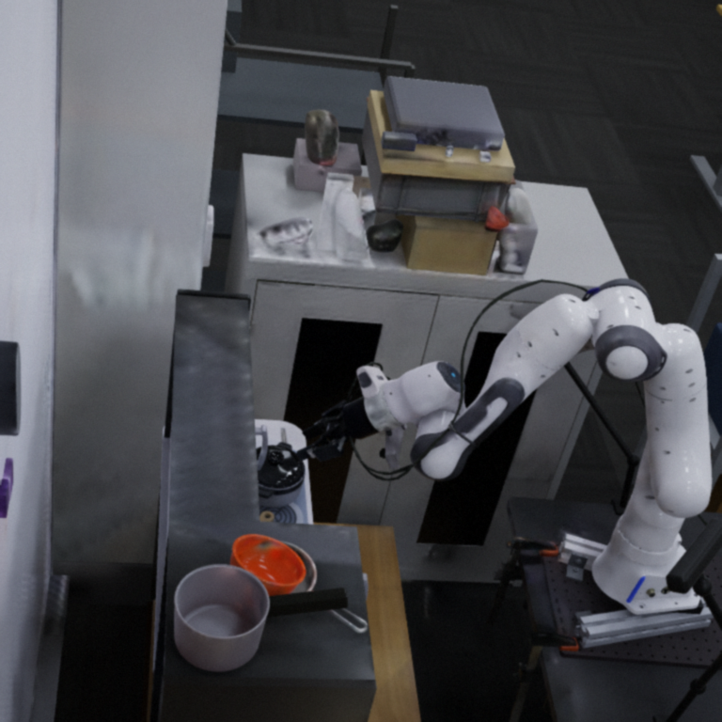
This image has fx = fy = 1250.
Estimate the distance between the camera and the pot at (227, 605). I need it in feet.
about 5.9 feet
Farther one, the dark case at (459, 123) or the surface at (684, 400)?
the dark case at (459, 123)
What's the camera-distance offset of the cardboard box at (420, 245) beyond the surface at (672, 476) in feet?
about 1.8 feet
Less than 4 feet from the camera: is that where the grey storage bin at (415, 200) is? (yes/no)
no
Estimate the distance between the camera and the surface at (340, 254). I need it in feet.
about 9.2 feet
In three-dimensional space, how far apart are the dark case at (459, 123) and the grey storage bin at (415, 200) in feet?
about 0.6 feet
What's farther from the viewpoint: the surface at (186, 602) or the surface at (320, 452)?
the surface at (320, 452)
Is the surface at (456, 428) farther from the camera than the surface at (290, 371)? (yes/no)
no
